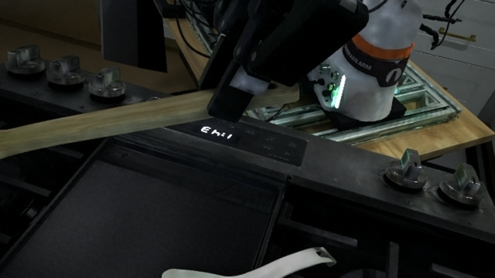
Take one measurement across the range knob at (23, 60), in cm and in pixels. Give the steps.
Real size ≈ 4.3 cm
Opposite edges: (20, 47), (27, 74)
Size in the image = sqrt((27 - 20)^2 + (74 - 47)^2) = 28 px
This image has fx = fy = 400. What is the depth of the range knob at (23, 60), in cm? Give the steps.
Depth = focal length * real size / size in the image = 400 * 4.3 / 28 = 61.4 cm
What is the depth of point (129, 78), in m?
2.104
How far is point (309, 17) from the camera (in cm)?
16.9
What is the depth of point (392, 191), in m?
0.510
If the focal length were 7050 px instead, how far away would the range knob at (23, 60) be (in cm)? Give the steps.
Depth = focal length * real size / size in the image = 7050 * 4.3 / 28 = 1082.7 cm
